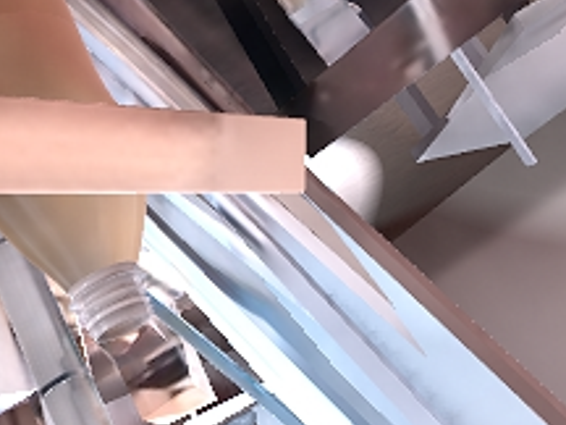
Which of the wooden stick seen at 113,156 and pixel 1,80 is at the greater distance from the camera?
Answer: pixel 1,80
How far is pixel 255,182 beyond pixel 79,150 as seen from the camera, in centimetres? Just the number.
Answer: 4.6
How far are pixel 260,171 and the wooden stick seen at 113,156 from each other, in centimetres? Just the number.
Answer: 5.8
